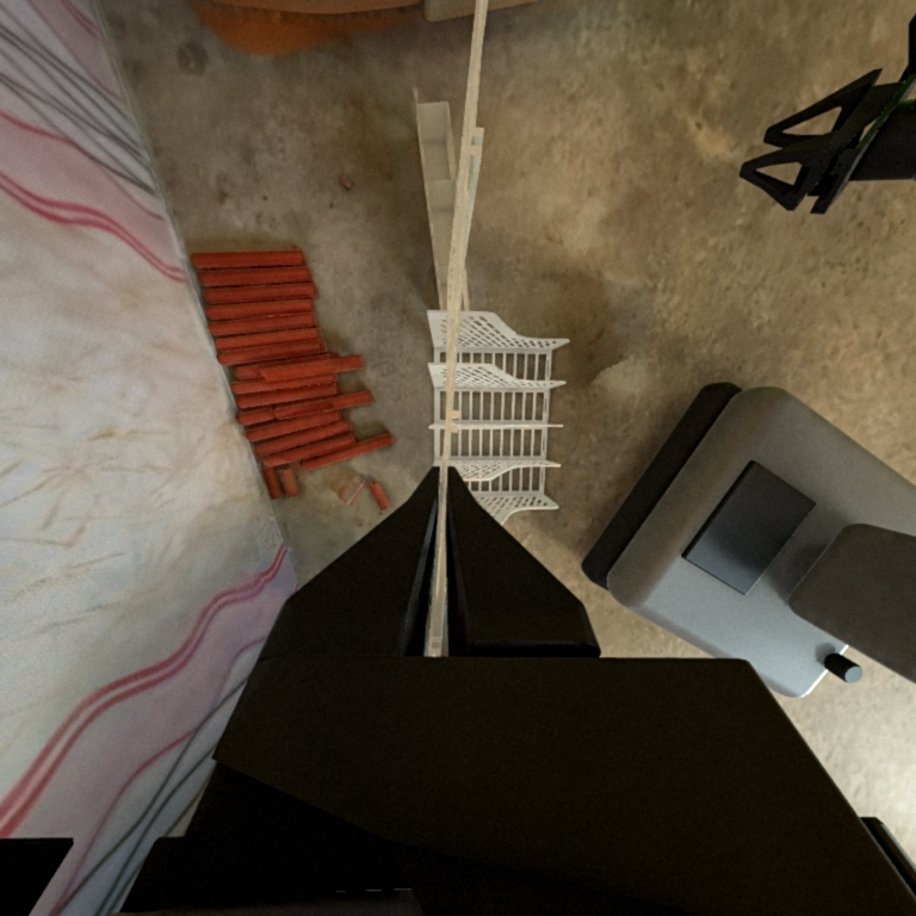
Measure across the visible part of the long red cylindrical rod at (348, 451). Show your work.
Physical size ≈ 20.4 cm
Edges: (303, 466), (392, 438)
Size in the image = sqrt((392 - 303)^2 + (466 - 438)^2) = 93 px
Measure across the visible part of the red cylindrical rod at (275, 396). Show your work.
Physical size ≈ 21.0 cm
Edges: (236, 402), (337, 387)
Size in the image = sqrt((337 - 236)^2 + (402 - 387)^2) = 102 px
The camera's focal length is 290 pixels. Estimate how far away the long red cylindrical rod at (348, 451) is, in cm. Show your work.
Distance from the camera = focal length * physical size / size in the image = 290 * 20.4 / 93 = 63.6 cm
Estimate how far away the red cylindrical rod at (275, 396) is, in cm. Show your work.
Distance from the camera = focal length * physical size / size in the image = 290 * 21.0 / 102 = 59.7 cm
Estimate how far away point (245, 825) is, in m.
0.055
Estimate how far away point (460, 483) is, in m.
0.094
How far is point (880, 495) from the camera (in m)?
0.500
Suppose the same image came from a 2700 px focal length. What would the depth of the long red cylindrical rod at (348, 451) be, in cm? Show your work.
Distance from the camera = focal length * physical size / size in the image = 2700 * 20.4 / 93 = 592.3 cm
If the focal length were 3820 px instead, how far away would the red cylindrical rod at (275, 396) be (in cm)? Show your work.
Distance from the camera = focal length * physical size / size in the image = 3820 * 21.0 / 102 = 786.5 cm
